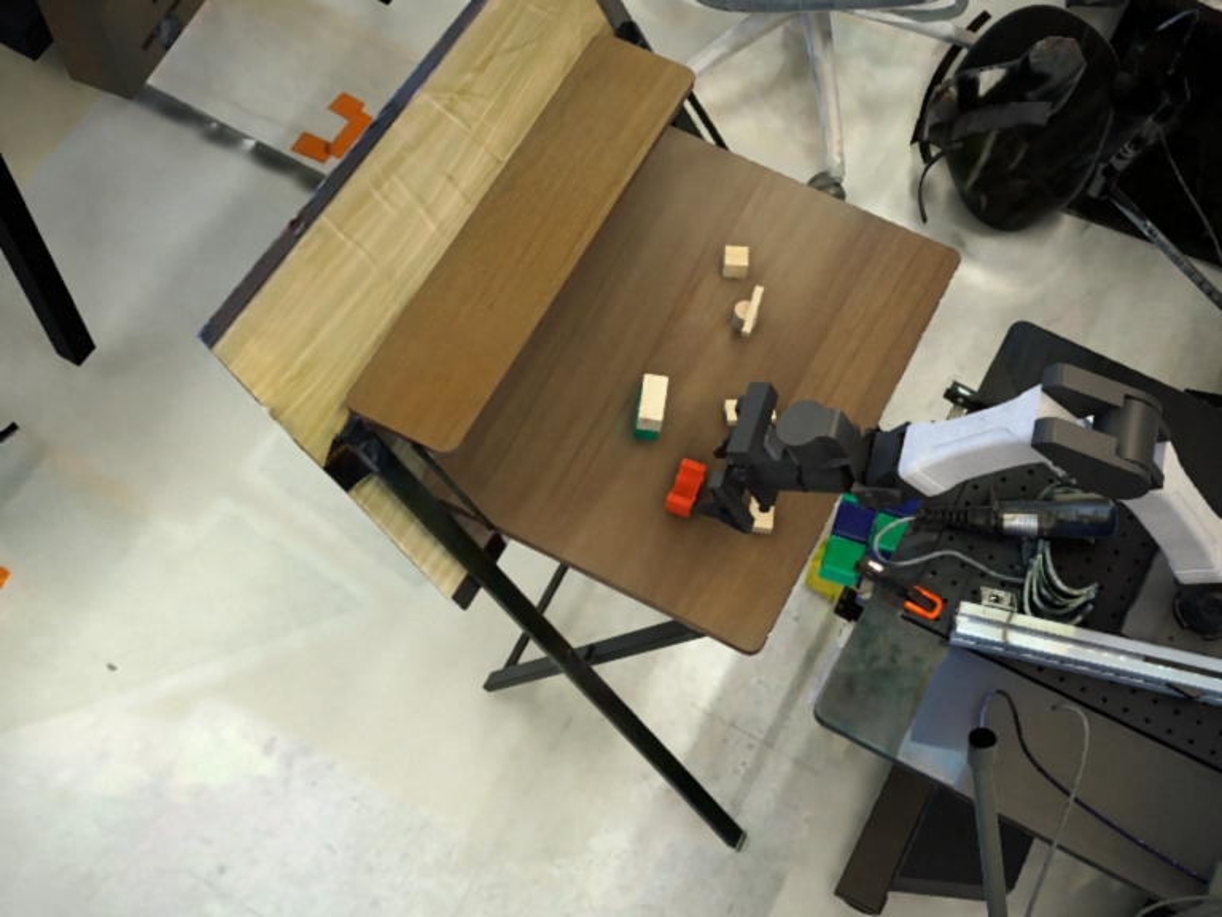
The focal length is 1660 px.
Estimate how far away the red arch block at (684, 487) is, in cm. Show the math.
True size ≈ 6.6 cm
Endpoints: (675, 512), (696, 461)
Size in pixels = √((696 − 675)² + (512 − 461)²) = 55 px
Distance = focal length × true size ÷ size in pixels = 1660 × 6.6 ÷ 55 = 199.2 cm
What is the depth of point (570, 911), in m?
2.457
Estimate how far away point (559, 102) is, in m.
2.102
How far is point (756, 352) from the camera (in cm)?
209.2
